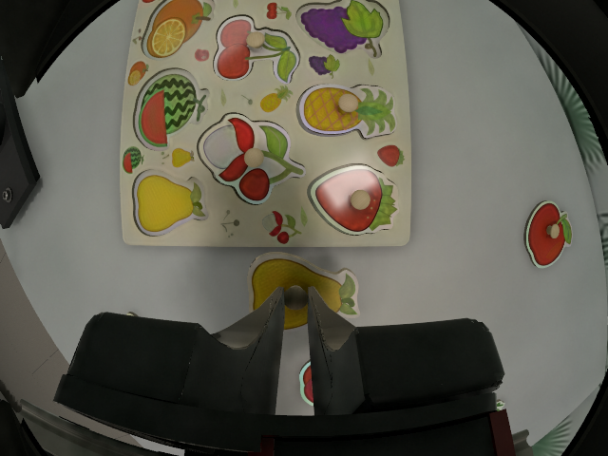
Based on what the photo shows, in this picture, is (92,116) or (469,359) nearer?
(469,359)

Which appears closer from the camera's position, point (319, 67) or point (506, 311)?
point (319, 67)

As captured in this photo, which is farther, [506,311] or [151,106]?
[506,311]

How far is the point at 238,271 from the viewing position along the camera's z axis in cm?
21.3

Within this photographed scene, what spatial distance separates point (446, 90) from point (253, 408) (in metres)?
0.235

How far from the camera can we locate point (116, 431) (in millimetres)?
1128

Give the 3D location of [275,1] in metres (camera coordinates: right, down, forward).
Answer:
(-0.021, -0.172, 0.176)

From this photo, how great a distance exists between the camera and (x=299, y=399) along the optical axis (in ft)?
0.754

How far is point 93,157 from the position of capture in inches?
7.87

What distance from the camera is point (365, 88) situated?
18.5 cm

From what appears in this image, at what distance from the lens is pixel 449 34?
184 millimetres

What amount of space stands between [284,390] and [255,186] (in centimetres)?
17.4

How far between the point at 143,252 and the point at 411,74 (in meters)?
0.251

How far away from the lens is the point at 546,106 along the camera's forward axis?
0.190m

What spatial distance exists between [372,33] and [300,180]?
0.126m

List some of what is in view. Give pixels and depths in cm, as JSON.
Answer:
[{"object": "fruit puzzle board", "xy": [169, 154], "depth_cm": 19.4}]

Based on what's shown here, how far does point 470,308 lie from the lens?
0.217m

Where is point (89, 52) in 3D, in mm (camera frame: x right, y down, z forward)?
(-199, -162, 185)
